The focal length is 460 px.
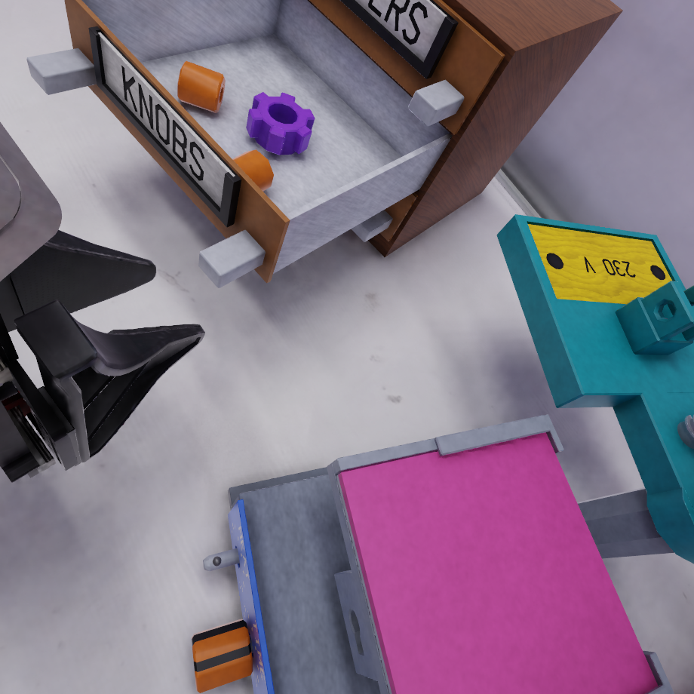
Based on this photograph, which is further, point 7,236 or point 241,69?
point 241,69

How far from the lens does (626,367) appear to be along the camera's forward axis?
28.0 centimetres

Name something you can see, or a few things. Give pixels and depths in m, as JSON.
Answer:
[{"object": "chest", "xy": [385, 160], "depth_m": 0.374}, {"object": "heat press", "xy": [591, 342], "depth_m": 0.280}, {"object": "control knob", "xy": [198, 86], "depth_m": 0.314}, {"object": "star knob", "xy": [293, 127], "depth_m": 0.323}]

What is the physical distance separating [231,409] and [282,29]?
1.079 feet

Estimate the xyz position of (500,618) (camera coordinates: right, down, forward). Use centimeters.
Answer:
(7.0, 12.4, 21.8)

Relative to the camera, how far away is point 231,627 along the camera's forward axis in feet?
0.813

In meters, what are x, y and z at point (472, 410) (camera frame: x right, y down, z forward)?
(0.107, 0.054, 0.400)

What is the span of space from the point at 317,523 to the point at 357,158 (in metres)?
0.270

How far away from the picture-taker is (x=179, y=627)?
10.58 inches

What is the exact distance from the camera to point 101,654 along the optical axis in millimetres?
253

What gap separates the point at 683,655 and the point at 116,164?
601 mm

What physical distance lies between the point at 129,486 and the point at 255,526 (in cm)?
9.1

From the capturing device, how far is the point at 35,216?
0.303 ft

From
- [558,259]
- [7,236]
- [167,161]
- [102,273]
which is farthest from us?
[558,259]

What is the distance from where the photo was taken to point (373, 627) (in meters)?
0.206

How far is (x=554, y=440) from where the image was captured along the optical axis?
0.885 ft

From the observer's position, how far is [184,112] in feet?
0.834

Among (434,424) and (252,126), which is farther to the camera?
(434,424)
